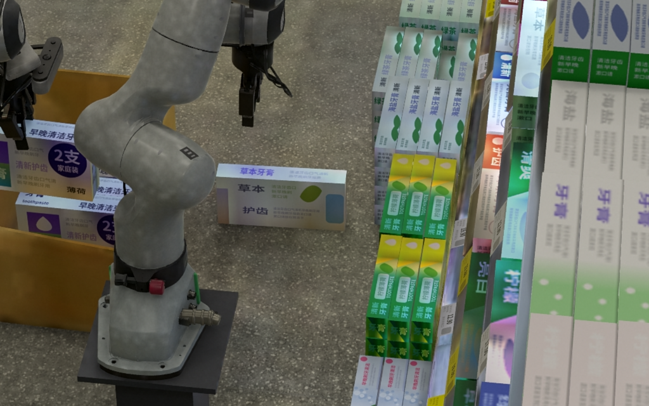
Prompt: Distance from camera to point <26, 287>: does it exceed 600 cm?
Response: no

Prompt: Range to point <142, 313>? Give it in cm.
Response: about 371 cm

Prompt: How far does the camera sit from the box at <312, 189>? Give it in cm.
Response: about 441 cm

